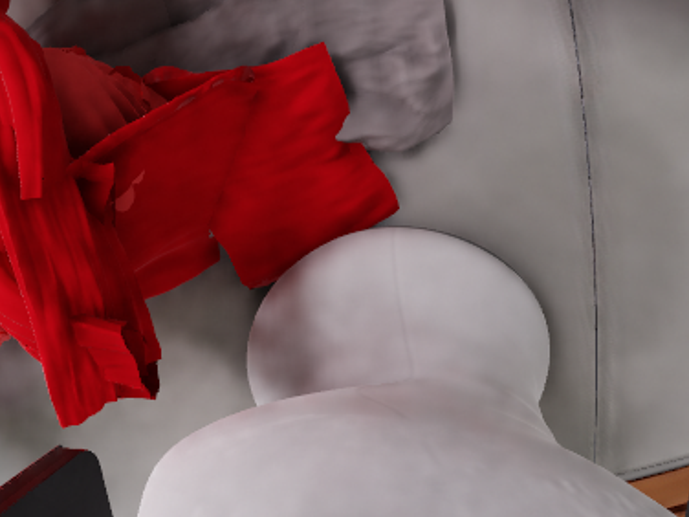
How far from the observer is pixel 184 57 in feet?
0.709

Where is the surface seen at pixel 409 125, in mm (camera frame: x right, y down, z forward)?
(27, -59, 223)

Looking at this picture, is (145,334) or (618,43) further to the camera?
(618,43)

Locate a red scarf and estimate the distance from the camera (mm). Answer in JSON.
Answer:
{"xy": [59, 275], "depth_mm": 138}

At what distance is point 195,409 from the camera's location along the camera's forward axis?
11.97 inches

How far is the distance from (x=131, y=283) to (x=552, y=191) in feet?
0.619

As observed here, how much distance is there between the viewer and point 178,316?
279 millimetres

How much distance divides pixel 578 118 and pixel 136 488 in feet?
1.226

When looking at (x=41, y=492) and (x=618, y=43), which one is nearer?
(x=41, y=492)

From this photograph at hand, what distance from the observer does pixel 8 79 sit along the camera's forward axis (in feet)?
0.416

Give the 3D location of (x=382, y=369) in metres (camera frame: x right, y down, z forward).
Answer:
(0.014, 0.043, 0.200)

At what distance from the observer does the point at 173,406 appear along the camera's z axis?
0.305m

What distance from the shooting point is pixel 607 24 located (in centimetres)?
20.0

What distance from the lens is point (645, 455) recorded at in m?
0.291

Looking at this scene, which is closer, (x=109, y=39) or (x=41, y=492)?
(x=41, y=492)

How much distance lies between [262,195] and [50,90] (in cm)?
10.7

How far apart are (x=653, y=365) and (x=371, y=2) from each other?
0.823 ft

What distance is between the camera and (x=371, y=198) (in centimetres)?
23.6
